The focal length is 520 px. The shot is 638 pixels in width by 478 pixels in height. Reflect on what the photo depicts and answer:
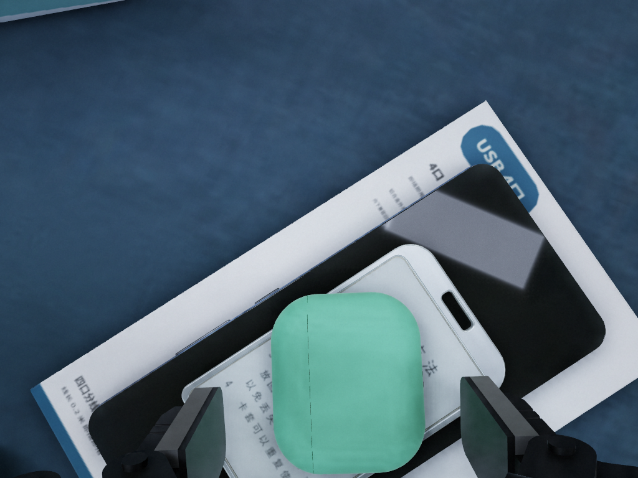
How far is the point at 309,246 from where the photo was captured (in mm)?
186

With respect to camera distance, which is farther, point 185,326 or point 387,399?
point 185,326

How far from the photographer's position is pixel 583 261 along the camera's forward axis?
18.3 cm

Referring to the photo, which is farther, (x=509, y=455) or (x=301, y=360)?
(x=301, y=360)

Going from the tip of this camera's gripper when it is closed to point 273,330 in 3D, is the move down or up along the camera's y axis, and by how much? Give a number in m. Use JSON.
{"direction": "up", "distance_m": 0.021}

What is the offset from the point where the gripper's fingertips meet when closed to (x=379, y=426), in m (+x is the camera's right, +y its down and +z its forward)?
(0.011, 0.004, 0.002)

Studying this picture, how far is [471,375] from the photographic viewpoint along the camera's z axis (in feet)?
0.556

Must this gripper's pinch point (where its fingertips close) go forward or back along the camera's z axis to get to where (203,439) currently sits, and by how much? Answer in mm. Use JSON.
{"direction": "back", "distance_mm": 22}

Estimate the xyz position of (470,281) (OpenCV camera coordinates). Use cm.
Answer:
(5.1, 1.4, 17.5)

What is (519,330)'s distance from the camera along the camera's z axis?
17.3 cm

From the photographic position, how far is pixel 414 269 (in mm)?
172

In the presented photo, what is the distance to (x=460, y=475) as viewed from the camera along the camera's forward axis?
177 millimetres

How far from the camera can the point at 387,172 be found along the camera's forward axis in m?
0.188

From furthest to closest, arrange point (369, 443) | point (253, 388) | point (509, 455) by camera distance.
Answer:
point (253, 388)
point (369, 443)
point (509, 455)

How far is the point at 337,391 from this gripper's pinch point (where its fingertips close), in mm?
7

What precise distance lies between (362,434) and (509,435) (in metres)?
0.050

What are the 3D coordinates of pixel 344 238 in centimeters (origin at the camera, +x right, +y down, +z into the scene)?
(0.9, 0.0, 18.6)

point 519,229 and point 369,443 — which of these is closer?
point 369,443

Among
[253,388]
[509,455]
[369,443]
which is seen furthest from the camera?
[253,388]

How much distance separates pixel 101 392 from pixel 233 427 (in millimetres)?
50

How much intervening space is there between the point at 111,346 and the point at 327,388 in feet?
0.273

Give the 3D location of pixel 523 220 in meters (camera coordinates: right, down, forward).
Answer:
(0.069, -0.006, 0.176)

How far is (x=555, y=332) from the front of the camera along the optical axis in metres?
0.172

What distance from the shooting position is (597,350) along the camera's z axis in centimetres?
18.0

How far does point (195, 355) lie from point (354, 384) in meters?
0.057

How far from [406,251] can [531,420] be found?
6.6 centimetres

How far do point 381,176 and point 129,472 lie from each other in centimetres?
12.5
